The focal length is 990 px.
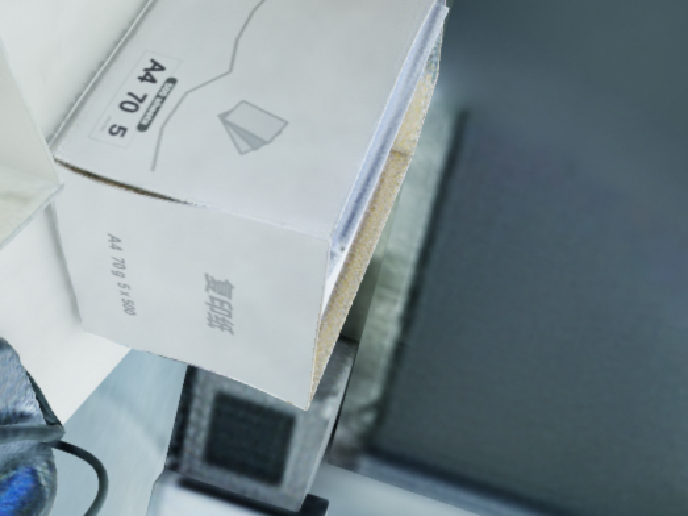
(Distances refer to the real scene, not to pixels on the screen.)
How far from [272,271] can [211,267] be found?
5.3 centimetres

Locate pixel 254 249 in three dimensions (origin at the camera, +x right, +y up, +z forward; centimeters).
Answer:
(-6.6, 0.6, 72.6)

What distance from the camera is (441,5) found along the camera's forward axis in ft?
2.880

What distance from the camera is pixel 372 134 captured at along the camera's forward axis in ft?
2.408

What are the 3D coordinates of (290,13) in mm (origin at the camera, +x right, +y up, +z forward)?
(-45, 202, 821)

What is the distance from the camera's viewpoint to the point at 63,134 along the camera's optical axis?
73.5 centimetres

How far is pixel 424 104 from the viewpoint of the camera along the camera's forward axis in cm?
99.4

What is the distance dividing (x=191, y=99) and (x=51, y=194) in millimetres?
304

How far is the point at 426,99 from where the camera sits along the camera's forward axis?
987mm

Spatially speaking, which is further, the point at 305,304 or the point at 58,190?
the point at 305,304

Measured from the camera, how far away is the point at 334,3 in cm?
83.2

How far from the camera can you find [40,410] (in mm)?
764

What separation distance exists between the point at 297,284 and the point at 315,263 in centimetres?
3.2

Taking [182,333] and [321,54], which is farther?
[182,333]

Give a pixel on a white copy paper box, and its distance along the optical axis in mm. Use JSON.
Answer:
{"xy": [174, 161], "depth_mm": 722}

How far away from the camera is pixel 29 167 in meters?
0.471

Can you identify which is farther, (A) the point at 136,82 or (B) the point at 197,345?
(B) the point at 197,345

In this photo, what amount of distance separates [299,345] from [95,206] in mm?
191
